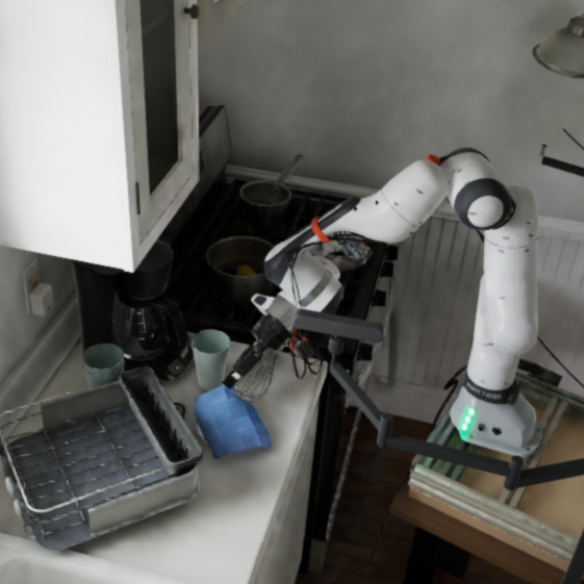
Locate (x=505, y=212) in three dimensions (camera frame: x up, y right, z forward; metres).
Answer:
(0.153, 0.413, 1.635)

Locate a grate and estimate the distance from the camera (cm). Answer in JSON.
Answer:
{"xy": [224, 324], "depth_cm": 215.1}

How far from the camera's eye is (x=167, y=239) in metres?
2.253

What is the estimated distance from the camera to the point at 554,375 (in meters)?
2.230

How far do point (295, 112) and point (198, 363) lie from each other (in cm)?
108.6

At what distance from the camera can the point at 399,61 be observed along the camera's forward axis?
252.9 centimetres

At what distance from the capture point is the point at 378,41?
8.236 feet

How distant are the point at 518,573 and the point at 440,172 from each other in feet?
2.902

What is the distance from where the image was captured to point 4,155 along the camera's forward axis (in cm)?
147.8

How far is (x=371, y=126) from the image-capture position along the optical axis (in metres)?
2.665

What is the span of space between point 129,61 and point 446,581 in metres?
1.985

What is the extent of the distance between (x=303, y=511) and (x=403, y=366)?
38.39 inches

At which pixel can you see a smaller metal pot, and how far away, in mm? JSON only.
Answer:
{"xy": [270, 208], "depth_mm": 2492}

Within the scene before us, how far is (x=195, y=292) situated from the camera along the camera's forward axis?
236.3 centimetres

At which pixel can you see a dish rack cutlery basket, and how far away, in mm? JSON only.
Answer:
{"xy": [136, 392], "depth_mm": 1859}

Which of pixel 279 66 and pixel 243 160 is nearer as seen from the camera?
pixel 279 66

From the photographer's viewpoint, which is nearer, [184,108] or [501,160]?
[184,108]

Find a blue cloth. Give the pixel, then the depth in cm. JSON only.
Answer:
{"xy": [246, 430], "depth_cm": 183.1}

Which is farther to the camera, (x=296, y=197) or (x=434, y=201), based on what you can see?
(x=296, y=197)

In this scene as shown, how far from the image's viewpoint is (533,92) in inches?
97.48

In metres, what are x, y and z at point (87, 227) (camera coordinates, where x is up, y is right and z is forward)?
(0.116, -0.367, 1.524)

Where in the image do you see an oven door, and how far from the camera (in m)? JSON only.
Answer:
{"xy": [340, 445], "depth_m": 2.396}
